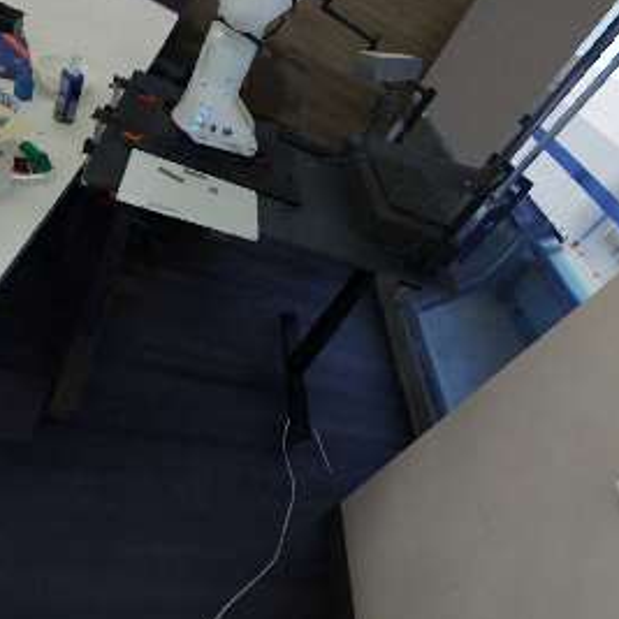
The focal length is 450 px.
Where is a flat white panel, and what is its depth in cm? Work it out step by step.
Pixel: (161, 191)
Edges: (125, 174), (257, 217)
Span in the image = √((257 − 125)² + (217 − 174)²) = 139 px
True span ≈ 29.3 cm
Distance from the camera = focal length × true span / span in the image = 450 × 29.3 / 139 = 94.9 cm
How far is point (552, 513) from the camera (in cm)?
89.1
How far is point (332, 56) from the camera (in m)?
2.852
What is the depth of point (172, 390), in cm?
164.0
